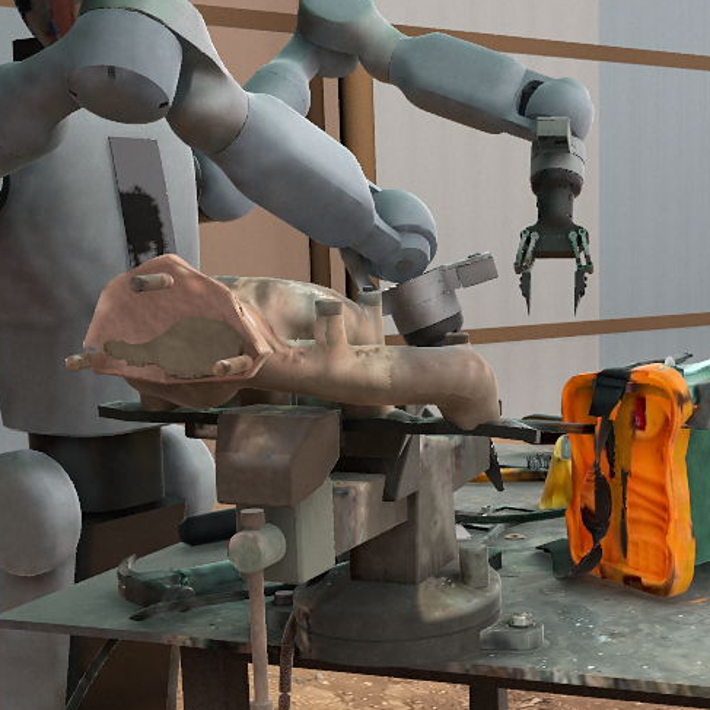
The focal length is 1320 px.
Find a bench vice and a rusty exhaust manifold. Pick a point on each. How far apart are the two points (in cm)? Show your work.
Bench vice: pixel (356, 494), depth ≈ 101.8 cm
Rusty exhaust manifold: pixel (156, 306), depth ≈ 85.7 cm
Offset across the image ≈ 16.4 cm
Depth offset = 101.8 - 85.7 = 16.1 cm
Distance = √(offset across the image² + depth offset²) = √(16.4² + 16.1²) = 23.0 cm
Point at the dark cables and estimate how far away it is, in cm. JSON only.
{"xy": [283, 706], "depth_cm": 112.1}
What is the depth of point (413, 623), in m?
1.076
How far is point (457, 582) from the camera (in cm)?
112.8
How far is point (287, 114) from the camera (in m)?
1.279
